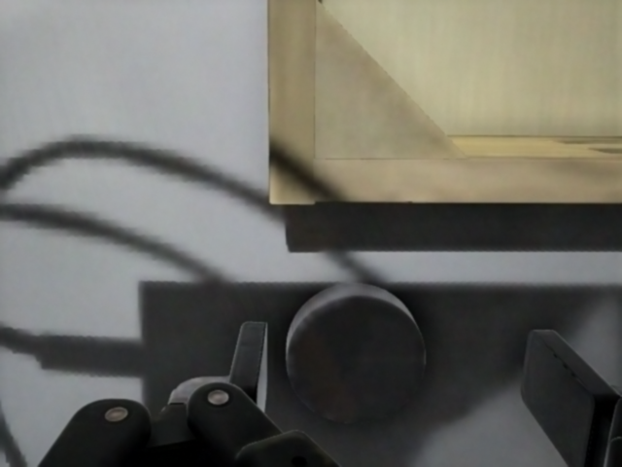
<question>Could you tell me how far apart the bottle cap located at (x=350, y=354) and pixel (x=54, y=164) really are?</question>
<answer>9.9 cm.</answer>
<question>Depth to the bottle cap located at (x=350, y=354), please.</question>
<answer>16.3 cm.</answer>
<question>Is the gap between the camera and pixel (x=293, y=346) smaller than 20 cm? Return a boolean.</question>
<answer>True</answer>
